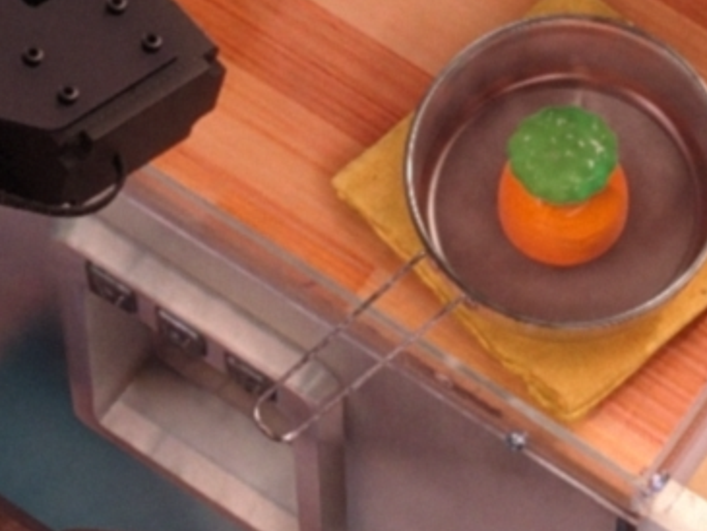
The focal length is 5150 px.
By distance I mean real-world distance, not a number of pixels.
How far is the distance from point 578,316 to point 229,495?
1.002ft

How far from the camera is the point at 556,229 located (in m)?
1.476

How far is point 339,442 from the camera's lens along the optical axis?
1657 millimetres

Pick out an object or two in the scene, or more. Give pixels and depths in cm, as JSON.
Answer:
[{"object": "silver metal saucepan", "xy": [469, 128], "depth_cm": 151.2}]

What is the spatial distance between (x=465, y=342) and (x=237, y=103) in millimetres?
101

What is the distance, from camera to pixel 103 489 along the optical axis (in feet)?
6.233

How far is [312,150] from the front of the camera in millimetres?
1521

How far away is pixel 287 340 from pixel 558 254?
0.148 meters

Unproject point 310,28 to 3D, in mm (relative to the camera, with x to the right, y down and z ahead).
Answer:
(-13, -71, 1535)

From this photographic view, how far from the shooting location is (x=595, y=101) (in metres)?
1.514

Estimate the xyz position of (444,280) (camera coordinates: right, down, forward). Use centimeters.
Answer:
(2.6, 0.4, 148.6)

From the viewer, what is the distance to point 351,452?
166.5cm

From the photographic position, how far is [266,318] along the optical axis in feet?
5.261

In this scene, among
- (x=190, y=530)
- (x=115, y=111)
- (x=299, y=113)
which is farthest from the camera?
(x=190, y=530)

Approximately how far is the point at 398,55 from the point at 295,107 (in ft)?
0.114

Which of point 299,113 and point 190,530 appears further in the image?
point 190,530

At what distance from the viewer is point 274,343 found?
63.33 inches
